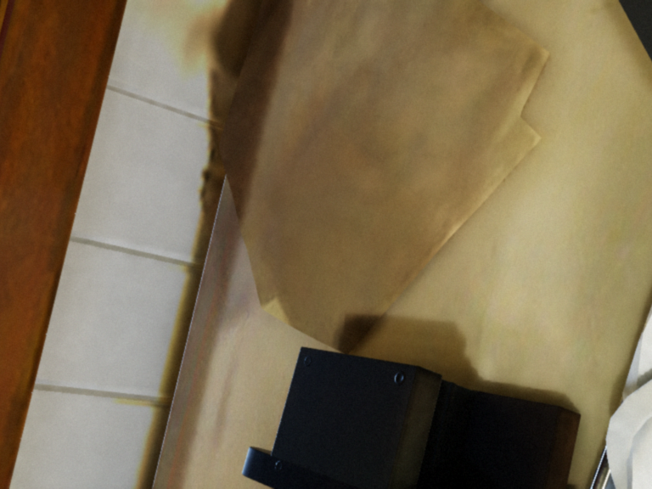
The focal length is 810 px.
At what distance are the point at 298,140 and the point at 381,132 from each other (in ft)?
0.190

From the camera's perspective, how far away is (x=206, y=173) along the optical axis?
18.71 inches

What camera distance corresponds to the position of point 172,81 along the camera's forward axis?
0.456m

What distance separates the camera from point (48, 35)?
23.3 cm

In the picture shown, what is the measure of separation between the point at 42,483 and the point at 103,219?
0.147 meters

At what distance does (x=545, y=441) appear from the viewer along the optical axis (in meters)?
0.227

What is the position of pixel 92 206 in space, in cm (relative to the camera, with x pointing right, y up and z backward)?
(-12.7, 2.1, -43.4)

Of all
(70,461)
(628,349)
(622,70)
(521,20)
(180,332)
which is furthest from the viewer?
(180,332)

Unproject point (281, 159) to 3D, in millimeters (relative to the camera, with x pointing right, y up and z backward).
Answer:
(-21, 40, -376)

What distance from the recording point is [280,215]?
1.204 feet

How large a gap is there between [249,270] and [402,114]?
4.41 inches

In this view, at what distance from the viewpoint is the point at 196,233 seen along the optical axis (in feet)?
1.558

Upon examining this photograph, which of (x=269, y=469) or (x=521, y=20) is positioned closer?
(x=269, y=469)

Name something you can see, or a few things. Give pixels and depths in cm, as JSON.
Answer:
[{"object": "brown paper", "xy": [361, 157], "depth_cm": 33.1}]

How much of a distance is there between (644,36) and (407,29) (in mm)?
211

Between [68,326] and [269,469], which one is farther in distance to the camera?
[68,326]

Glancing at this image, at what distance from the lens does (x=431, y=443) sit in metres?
0.238

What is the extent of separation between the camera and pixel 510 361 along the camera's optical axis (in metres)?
0.257
